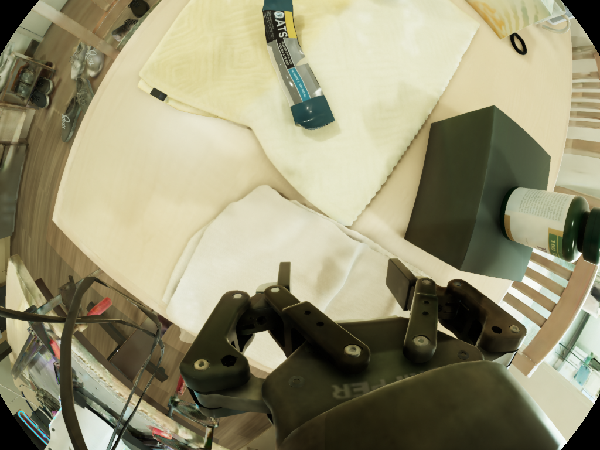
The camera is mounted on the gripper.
Please tell me the depth of the chair near x=525, y=361 as seen from the camera. Report lengths in centimeters. Roughly is fine. Answer: 28cm.
how far the chair near x=525, y=361 from the medicine bottle near x=556, y=220
Report lengths in centimeters. Roughly is fine. Answer: 46cm.
Depth estimate for the spot at pixel x=441, y=71, please. Report lengths in centimeters. Roughly is fine. Answer: 22cm.
Find the distance between the light grey sneaker near x=92, y=59 and the camera. Report lengths in centimeters. Roughly is fine. Answer: 72cm.
What's the as-the-crow-flies distance from the snack bar wrapper near x=278, y=40 to the spot at pixel x=67, y=222? Report lengths in centimeters. Roughly is fine. Answer: 38cm.
Calculate the distance from the black box near x=457, y=186 to the light grey sneaker near x=92, y=59. Report lengths in centimeters. Roughly is fine. Answer: 165cm.
When you look at this photo, can you tell me which of the two, the medicine bottle near x=556, y=220 or the snack bar wrapper near x=278, y=40, is positioned farther away from the camera that took it? Answer: The snack bar wrapper.
How far is the spot at pixel x=283, y=296 located from the spot at pixel x=180, y=269? Report lengths in centimeters. Roughly is fine. Answer: 20cm.
